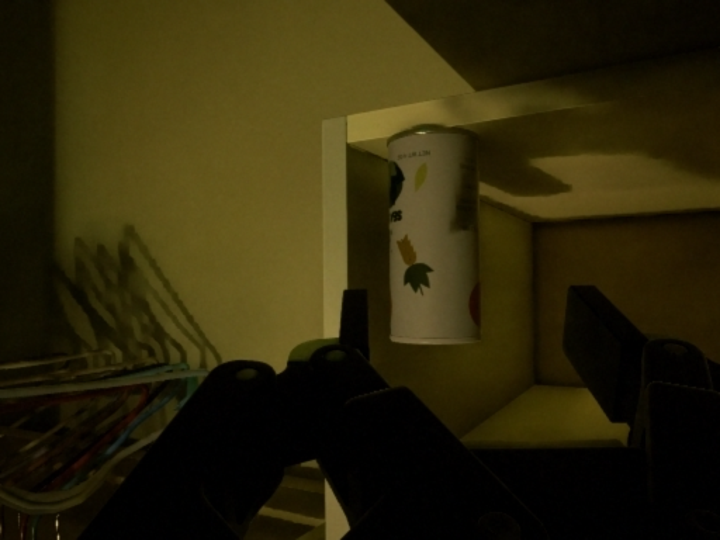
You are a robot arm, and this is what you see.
(1) need to line up on the shaker can near 435,168, how much each way
Solution: 1 mm left and 30 mm up
(2) I need to know whether pixel 630,103 is less than 60 mm from the hand's fingertips. Return a boolean.
Solution: false
(3) How far apart are the jaw tips and pixel 350,273?
Solution: 98 mm
(4) Check the distance from my fingertips to pixel 713,104.
Solution: 132 mm
(5) Find the depth of the shaker can near 435,168.
Solution: 235 mm
